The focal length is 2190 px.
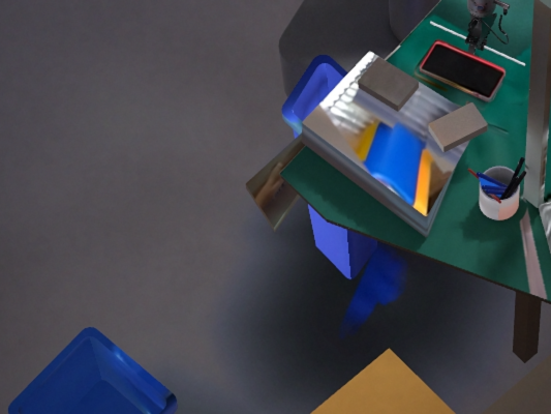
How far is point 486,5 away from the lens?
14.045ft

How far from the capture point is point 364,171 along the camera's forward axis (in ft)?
14.086

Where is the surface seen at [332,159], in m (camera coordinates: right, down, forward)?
(0.114, -0.094, 4.376)

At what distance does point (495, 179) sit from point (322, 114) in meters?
0.368

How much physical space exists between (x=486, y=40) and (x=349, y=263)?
2.596 ft

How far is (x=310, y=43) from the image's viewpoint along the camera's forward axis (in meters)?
5.107

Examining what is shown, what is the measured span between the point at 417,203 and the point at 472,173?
12.3cm

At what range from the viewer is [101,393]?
4931mm

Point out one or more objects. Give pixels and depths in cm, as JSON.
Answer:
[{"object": "red phone", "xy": [442, 64], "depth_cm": 448.7}, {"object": "dark grey block", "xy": [392, 86], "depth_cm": 435.1}]

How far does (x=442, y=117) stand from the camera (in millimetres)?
4308

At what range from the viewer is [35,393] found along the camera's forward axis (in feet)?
15.549

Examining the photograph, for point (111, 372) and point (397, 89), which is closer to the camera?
point (397, 89)

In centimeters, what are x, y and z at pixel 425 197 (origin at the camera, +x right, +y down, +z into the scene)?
(29.1, -1.9, 425.0)

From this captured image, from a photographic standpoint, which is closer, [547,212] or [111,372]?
[547,212]

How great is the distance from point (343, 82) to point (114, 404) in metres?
1.003

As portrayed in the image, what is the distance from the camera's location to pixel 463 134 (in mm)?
4286

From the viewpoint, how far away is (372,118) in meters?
4.345
